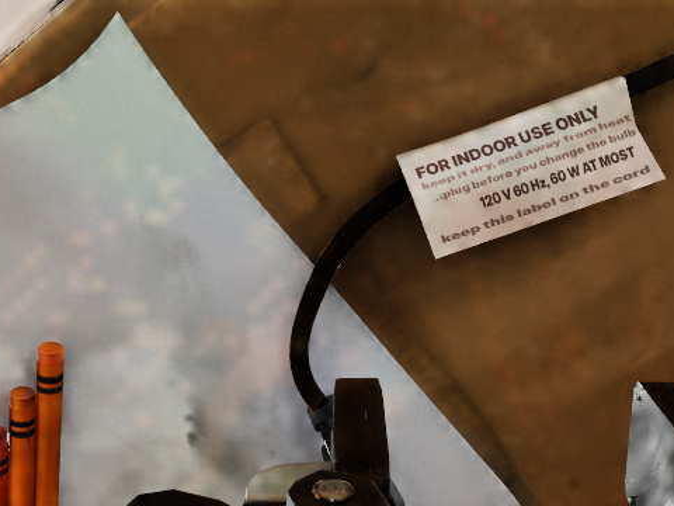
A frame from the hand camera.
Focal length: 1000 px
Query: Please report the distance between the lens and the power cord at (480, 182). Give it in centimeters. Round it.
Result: 26 centimeters.
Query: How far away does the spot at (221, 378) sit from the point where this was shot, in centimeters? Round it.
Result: That's 31 centimeters.
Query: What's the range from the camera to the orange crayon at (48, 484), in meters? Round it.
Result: 0.31 meters, roughly.
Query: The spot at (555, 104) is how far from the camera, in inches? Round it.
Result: Approximately 11 inches.
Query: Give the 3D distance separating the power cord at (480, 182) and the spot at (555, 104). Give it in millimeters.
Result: Estimated: 30 millimeters.
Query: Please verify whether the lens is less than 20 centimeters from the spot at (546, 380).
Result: No
